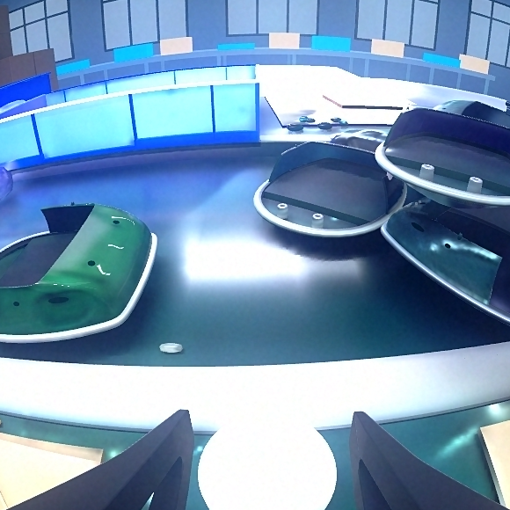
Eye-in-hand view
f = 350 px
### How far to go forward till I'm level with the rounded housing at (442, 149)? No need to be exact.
0.24 metres forward.

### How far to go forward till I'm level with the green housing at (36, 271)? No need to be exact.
0.15 metres forward.

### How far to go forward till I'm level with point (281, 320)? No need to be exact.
0.15 metres forward.

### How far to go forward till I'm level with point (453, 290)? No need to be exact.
0.13 metres forward.

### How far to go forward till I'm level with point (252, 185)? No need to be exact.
0.37 metres forward.

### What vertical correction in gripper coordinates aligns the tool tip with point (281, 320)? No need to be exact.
It's 0.04 metres down.

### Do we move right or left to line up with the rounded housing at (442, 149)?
Hmm, right.

